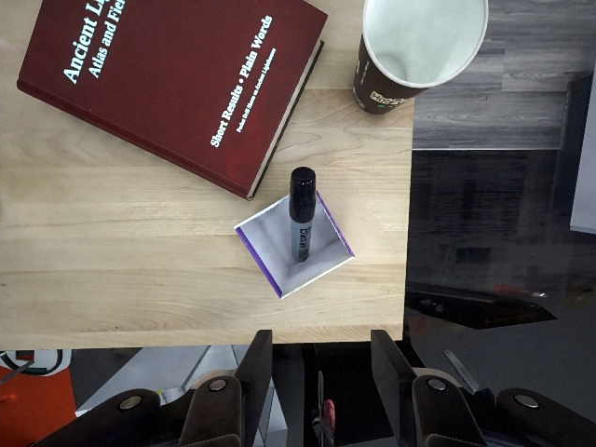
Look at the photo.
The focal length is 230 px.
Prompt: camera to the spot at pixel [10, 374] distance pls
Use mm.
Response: The camera is 1242 millimeters from the spot at pixel [10, 374].

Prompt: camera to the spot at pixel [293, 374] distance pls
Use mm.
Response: The camera is 1296 millimeters from the spot at pixel [293, 374].

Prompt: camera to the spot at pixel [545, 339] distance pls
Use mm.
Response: The camera is 1186 millimeters from the spot at pixel [545, 339].

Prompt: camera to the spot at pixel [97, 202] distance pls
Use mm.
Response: The camera is 295 millimeters from the spot at pixel [97, 202].

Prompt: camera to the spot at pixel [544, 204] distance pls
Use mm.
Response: The camera is 1083 millimeters from the spot at pixel [544, 204].

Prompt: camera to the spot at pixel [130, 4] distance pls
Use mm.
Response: The camera is 226 millimeters from the spot at pixel [130, 4].

